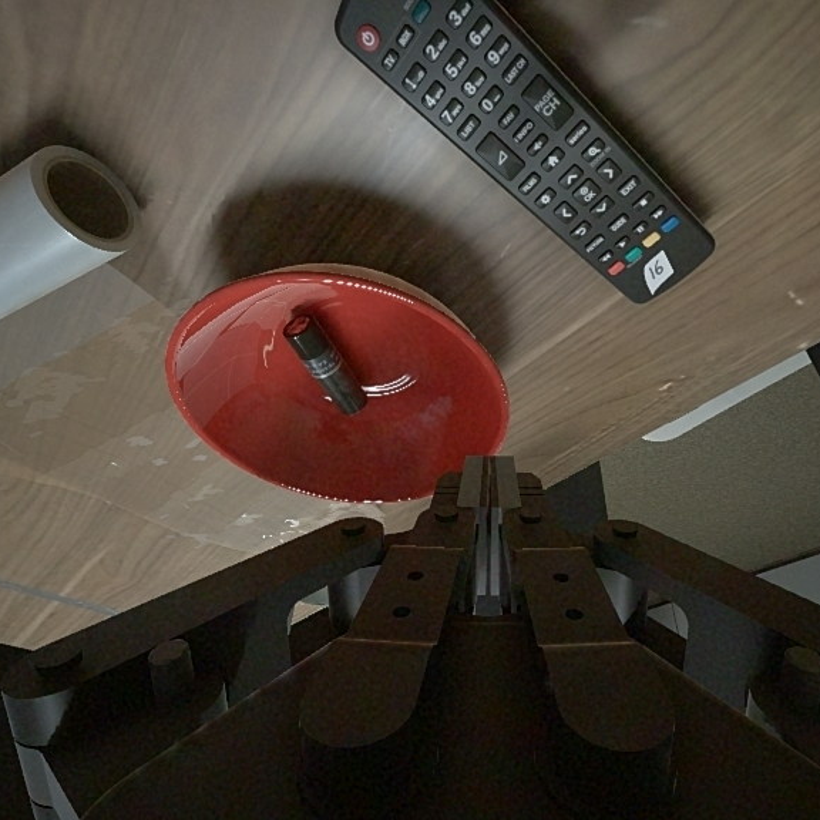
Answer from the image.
If the jaws kept going straight ahead, would they pass within 0.05 m of the small black cylinder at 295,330? Yes or no?
Answer: No
The black tv remote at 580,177, relative to the gripper: left side or right side?
Answer: Right
In the approach direction, what's the distance between the fingertips and the cling film roll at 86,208? Roughly is fine.
Answer: 0.12 m
how far forward along the gripper's pointing direction is the small black cylinder relative to the finger tips
Roughly is fine.
Answer: 0.13 m
In this wrist-cam shot, is the cling film roll on the left or the right side of the fingers?
Answer: Left
How far should the end effector advance along its axis to be level with the black tv remote? Roughly is fine.
Answer: 0.09 m
sideways move needed to align with the spot at 372,94? Roughly is fine.
Answer: Left 0.05 m
distance left right from fingers to the spot at 406,91? Roughly is fine.
Answer: Left 0.03 m
